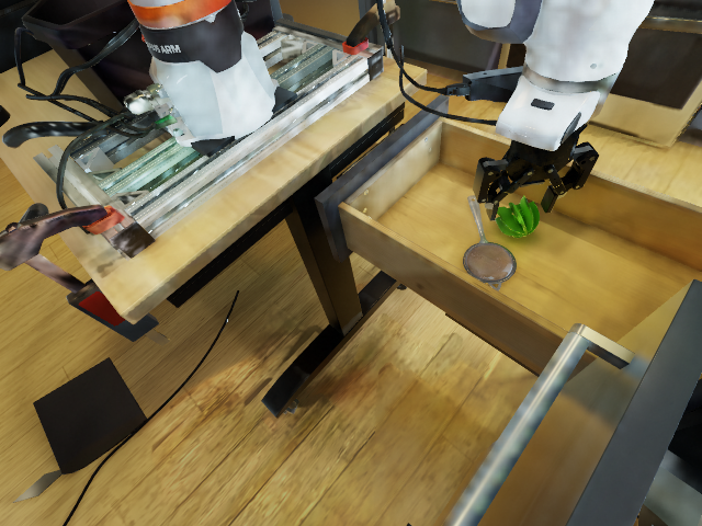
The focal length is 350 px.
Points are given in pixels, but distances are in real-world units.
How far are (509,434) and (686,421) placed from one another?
191mm

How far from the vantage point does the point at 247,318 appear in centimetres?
124.1

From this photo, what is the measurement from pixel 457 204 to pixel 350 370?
671mm

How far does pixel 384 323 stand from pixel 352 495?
486mm

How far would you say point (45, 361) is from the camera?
1.256 meters

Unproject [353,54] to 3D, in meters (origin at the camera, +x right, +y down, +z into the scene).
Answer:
(0.005, -0.352, 0.588)

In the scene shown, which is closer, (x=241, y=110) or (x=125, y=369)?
(x=241, y=110)

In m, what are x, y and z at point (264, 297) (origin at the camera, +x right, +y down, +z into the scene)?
(-0.316, 0.127, 1.281)

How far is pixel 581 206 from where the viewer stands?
53.2 centimetres

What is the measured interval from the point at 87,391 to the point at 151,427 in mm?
289

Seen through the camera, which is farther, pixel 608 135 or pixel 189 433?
pixel 608 135

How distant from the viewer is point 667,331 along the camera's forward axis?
184 millimetres

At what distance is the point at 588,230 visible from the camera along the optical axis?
0.539 meters

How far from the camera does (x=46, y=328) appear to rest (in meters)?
1.340

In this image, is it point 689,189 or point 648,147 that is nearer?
point 689,189

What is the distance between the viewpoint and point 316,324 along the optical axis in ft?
3.898

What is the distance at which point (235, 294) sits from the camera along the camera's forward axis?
51.51 inches
